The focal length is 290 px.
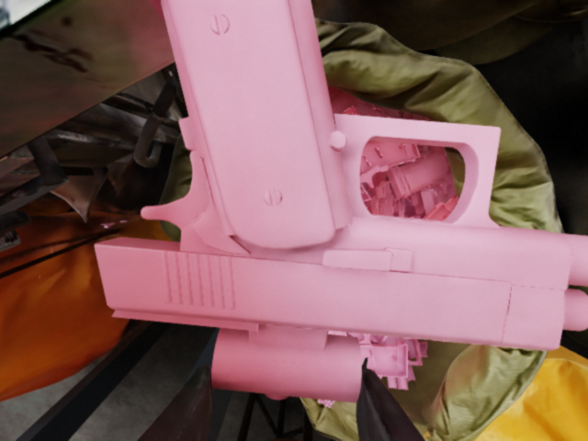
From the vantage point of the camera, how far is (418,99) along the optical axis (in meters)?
0.291

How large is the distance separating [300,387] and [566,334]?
4.503ft

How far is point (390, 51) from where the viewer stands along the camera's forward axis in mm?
275

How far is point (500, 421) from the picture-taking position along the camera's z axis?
38.9cm

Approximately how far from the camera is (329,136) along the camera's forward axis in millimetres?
78

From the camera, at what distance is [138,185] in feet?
3.300

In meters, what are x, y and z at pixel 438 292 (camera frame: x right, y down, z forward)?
(0.040, 0.020, 0.081)

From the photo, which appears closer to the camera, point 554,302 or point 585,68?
point 554,302

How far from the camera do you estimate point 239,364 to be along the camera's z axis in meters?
0.087

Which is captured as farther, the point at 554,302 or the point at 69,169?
the point at 69,169

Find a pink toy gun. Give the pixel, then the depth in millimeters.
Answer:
[288,168], 73 millimeters

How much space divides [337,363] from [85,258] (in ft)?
2.934

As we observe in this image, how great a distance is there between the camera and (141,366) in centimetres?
111.3

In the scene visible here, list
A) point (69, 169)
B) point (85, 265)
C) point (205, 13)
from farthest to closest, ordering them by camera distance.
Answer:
point (85, 265) > point (69, 169) > point (205, 13)

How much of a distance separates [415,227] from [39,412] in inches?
67.44

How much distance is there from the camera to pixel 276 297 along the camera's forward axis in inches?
3.20

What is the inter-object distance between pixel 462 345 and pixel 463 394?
159 millimetres

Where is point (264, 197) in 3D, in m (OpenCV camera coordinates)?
(-0.008, -0.006, 0.073)
